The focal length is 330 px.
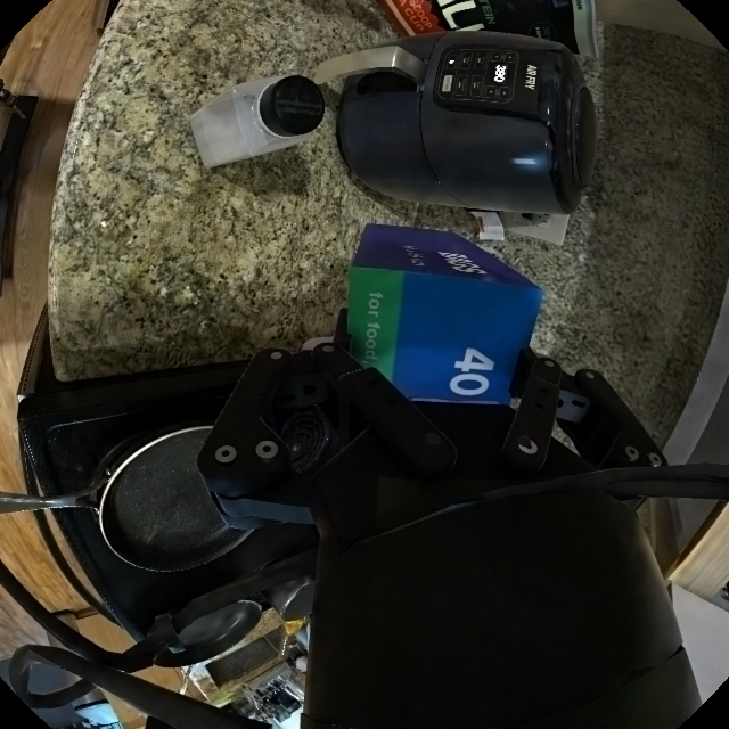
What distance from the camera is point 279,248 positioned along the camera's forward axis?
0.441 m

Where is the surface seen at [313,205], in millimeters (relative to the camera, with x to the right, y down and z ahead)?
(-75, -236, 448)

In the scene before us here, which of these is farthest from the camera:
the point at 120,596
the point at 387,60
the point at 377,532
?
the point at 120,596

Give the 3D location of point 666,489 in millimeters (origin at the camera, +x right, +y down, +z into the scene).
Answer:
(61, 25, 44)

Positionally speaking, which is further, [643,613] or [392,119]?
[392,119]

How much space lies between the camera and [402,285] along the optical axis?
121 millimetres

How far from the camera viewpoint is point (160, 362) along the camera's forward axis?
37.4cm

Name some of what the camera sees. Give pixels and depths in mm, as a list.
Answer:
- oven door (81,590): 363 mm
- air fryer basket (370,120): 339 mm
- black frying pan (155,532): 381 mm
- black air fryer (493,129): 261 mm

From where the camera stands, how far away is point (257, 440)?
0.260ft

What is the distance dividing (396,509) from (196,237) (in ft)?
1.301

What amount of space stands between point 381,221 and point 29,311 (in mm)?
1221

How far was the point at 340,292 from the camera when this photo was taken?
563mm

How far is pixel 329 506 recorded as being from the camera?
0.067 metres

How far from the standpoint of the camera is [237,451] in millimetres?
75

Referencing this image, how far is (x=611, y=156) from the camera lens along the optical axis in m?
0.353

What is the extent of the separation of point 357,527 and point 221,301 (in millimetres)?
413

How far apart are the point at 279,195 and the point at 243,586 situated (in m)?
0.450

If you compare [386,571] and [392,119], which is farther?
[392,119]
